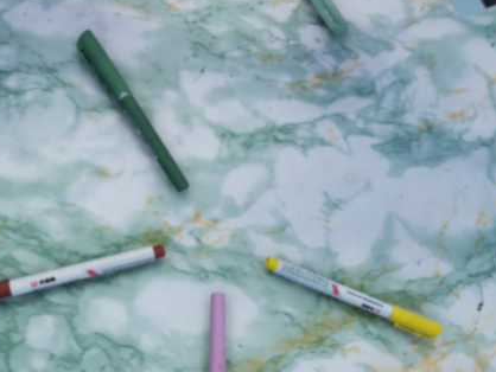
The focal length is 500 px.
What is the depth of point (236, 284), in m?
0.35
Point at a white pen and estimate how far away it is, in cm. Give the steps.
Pixel: (105, 262)
Opposite edges: (10, 288), (164, 250)
Size in pixels = sqrt((164 - 10)**2 + (288 - 250)**2) = 159 px
Physical size ~ 10.0 cm
Distance from the camera = focal length * physical size / size in pixels = 500 * 10.0 / 159 = 31.4 cm
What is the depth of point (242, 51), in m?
0.40
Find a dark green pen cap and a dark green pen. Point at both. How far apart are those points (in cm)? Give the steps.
Dark green pen cap: at (89, 46), depth ~ 35.9 cm
Dark green pen: at (164, 161), depth ~ 35.3 cm
Difference across the image ~ 10.0 cm
Depth difference = 35.9 - 35.3 = 0.6 cm
Straight-line distance = sqrt(difference across the image**2 + depth difference**2) = sqrt(10.0**2 + 0.6**2) = 10.0 cm
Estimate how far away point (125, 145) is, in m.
0.36
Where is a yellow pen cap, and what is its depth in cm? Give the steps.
Pixel: (418, 320)
Opposite edges: (391, 314), (440, 334)
Size in pixels = sqrt((440 - 391)**2 + (334 - 314)**2) = 53 px
Physical size ~ 4.0 cm
Distance from the camera = focal length * physical size / size in pixels = 500 * 4.0 / 53 = 37.7 cm
